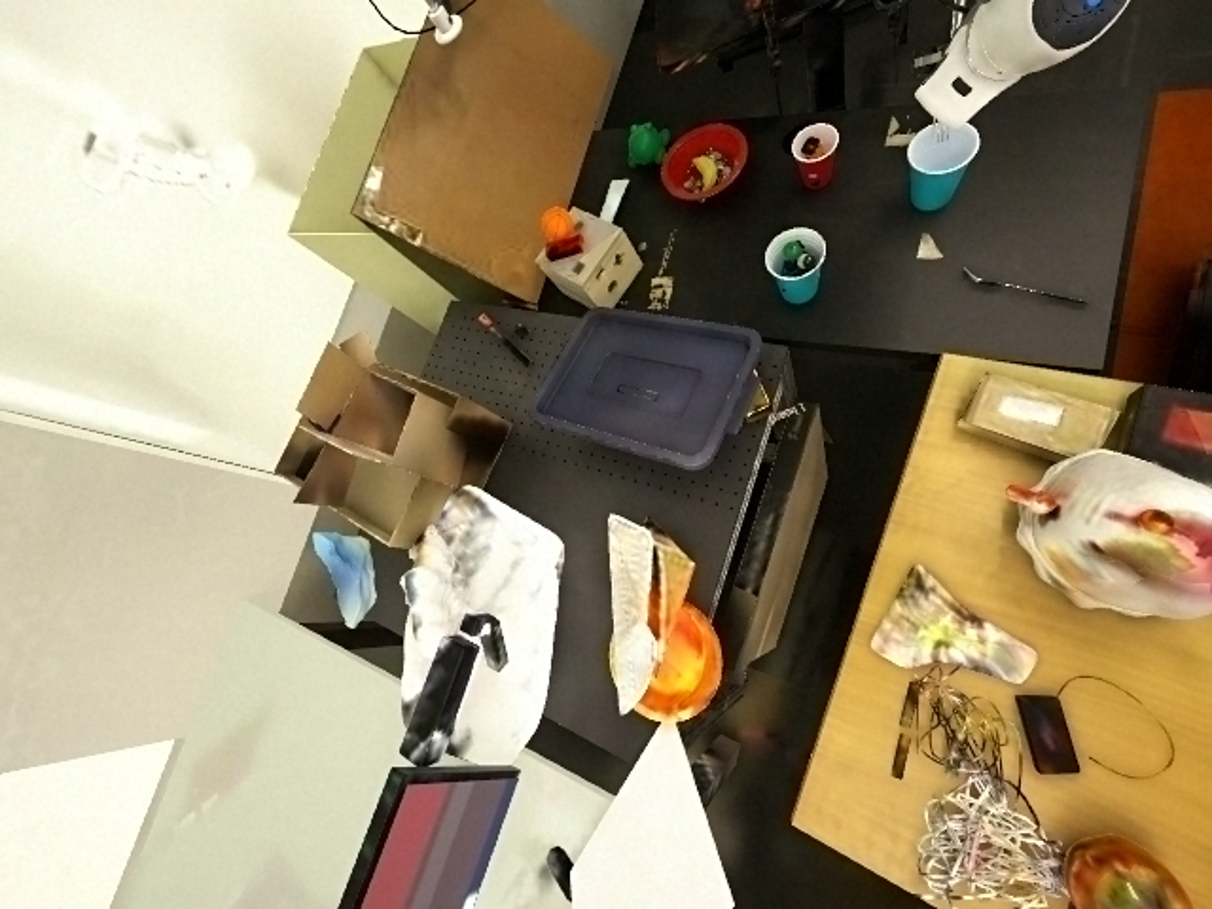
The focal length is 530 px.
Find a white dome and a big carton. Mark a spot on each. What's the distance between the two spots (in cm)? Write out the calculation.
White dome: pixel (1142, 559), depth: about 55.9 cm
Big carton: pixel (374, 474), depth: about 102.1 cm
Gap in the image plane: about 101.2 cm
Depth gap = 102.1 - 55.9 = 46.2 cm
Total distance = sqrt(gap in the image plane^2 + depth gap^2) = sqrt(101.2^2 + 46.2^2) = 111.2 cm
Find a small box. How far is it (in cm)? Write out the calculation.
Location: (1046, 434)
Edges: (1028, 452), (1047, 390)
Size in pixels = sqrt((1047 - 1028)^2 + (452 - 390)^2) = 65 px
Actual size: about 8.9 cm
Depth = focal length * actual size / size in pixels = 530 * 8.9 / 65 = 72.6 cm
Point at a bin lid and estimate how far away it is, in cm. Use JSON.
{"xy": [608, 389], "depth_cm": 94.0}
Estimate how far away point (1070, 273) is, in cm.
82.6
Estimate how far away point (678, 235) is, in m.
1.13
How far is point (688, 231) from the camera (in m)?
1.12
